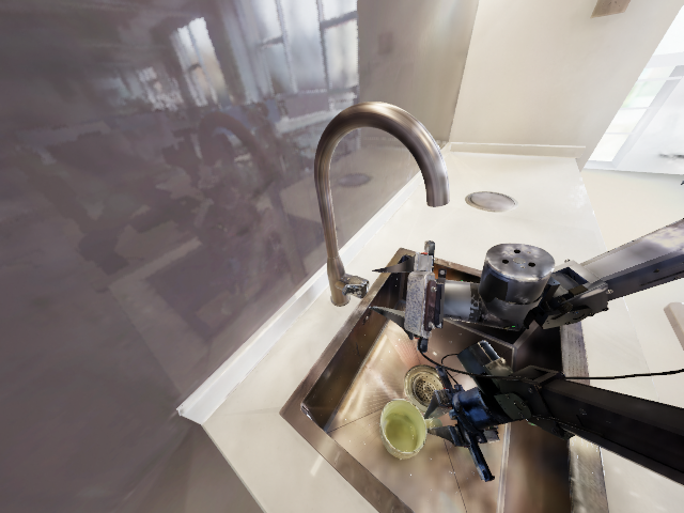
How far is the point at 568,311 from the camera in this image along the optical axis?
9.62 inches

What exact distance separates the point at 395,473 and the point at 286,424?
0.28 metres

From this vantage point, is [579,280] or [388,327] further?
[388,327]

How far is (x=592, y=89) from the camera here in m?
0.89

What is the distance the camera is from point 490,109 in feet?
3.64

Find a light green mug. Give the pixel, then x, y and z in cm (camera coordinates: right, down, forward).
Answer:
[399, 413], at (13.4, 36.6, 49.0)

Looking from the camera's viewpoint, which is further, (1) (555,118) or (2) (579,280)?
(1) (555,118)

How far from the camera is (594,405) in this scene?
21.0 cm

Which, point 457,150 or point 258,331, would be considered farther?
point 457,150

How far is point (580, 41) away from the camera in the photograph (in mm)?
845

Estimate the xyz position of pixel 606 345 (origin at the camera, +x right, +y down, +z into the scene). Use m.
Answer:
(0.470, 0.159, 0.373)

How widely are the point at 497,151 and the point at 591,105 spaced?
347mm

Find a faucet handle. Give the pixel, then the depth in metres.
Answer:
(355, 289), 0.385 metres

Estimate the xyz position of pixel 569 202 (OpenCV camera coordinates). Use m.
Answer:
(0.796, -0.189, 0.735)

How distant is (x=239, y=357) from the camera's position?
373 millimetres

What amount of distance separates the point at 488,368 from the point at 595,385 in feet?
0.53

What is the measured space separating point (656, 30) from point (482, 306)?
1.37 metres

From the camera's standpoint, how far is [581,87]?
2.974ft

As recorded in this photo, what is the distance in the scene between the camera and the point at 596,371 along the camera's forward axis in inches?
13.58
